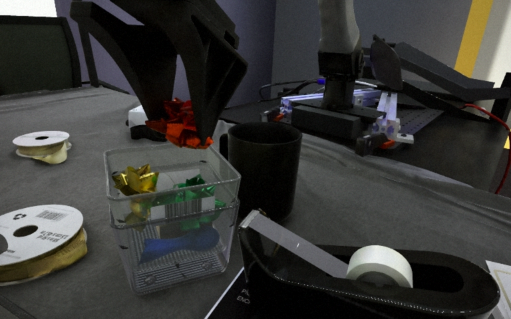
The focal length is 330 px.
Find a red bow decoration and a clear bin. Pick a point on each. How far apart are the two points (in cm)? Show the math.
Red bow decoration: pixel (177, 125), depth ≈ 26.8 cm
Clear bin: pixel (187, 249), depth ≈ 26.4 cm
Gap in the image plane ≈ 10.2 cm
Depth gap = 26.8 − 26.4 = 0.4 cm
Straight-line distance = √(gap in the image plane² + depth gap²) = √(10.2² + 0.4²) = 10.2 cm
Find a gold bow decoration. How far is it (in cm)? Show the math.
Location: (129, 181)
Edge pixels: (115, 183), (158, 176)
Size in pixels = √((158 − 115)² + (183 − 176)²) = 44 px
True size ≈ 3.8 cm
Depth = focal length × true size / size in pixels = 330 × 3.8 / 44 = 28.5 cm
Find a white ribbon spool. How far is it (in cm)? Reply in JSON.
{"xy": [46, 145], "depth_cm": 52.9}
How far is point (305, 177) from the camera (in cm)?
50.6
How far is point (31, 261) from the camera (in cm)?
28.2
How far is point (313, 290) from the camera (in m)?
0.207
